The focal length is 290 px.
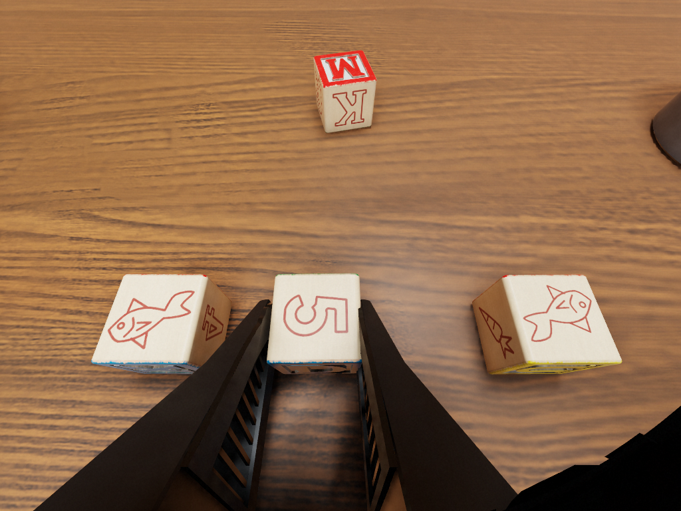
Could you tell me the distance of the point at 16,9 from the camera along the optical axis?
0.823 feet

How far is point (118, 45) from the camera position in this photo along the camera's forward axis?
226mm

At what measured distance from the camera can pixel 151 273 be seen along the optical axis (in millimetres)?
137

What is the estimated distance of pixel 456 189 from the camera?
0.16 meters

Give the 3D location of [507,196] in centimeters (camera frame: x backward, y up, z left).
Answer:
(-15.9, 3.2, -9.0)

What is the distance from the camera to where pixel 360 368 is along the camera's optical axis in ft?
0.33

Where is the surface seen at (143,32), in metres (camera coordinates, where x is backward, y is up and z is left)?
(-0.235, 0.178, 0.157)

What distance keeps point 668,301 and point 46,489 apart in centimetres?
25.4

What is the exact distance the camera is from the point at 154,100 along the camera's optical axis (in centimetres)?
19.5

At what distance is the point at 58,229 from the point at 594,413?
25.0cm

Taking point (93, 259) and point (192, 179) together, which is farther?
point (192, 179)

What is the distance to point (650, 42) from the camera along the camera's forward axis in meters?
0.23

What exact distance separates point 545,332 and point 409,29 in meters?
0.25

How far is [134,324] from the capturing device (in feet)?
0.31

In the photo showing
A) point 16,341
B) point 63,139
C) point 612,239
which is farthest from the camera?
point 63,139

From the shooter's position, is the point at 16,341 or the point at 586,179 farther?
the point at 586,179

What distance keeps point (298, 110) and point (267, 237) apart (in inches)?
3.83
